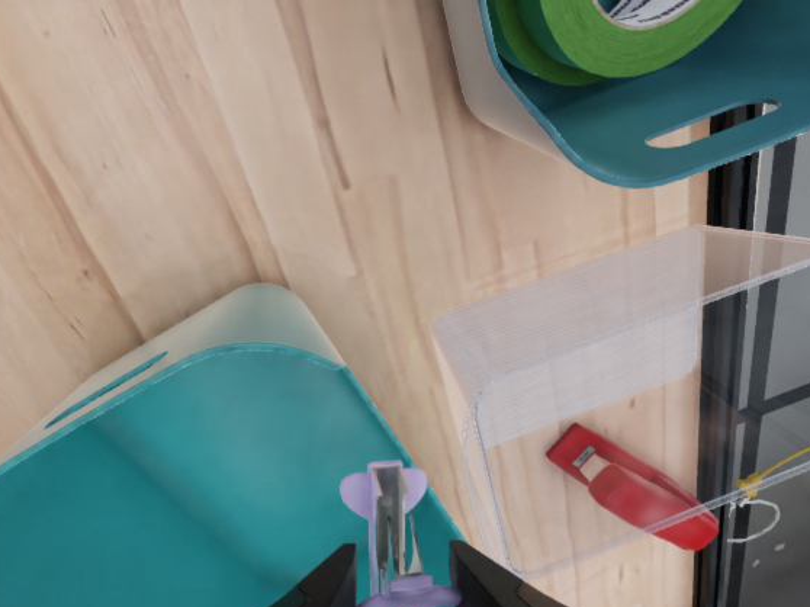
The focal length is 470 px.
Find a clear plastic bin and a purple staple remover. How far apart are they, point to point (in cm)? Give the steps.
Clear plastic bin: pixel (757, 337), depth ~ 32.7 cm
Purple staple remover: pixel (385, 506), depth ~ 15.7 cm
Offset in the image plane ~ 26.5 cm
Depth offset = 32.7 - 15.7 = 17.0 cm
Straight-line distance = sqrt(offset in the image plane**2 + depth offset**2) = sqrt(26.5**2 + 17.0**2) = 31.5 cm
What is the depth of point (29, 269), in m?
0.26
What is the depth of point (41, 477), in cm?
24.5
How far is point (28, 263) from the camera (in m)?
0.26
